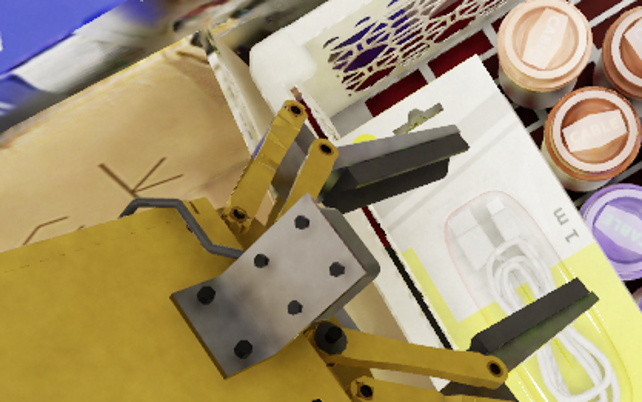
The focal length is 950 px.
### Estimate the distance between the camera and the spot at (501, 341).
Estimated at 316 mm.

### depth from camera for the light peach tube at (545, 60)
Maybe 512 mm.

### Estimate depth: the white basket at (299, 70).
Somewhere near 464 mm.

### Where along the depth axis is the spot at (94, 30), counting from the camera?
About 451 mm.

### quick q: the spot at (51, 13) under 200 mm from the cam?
No.

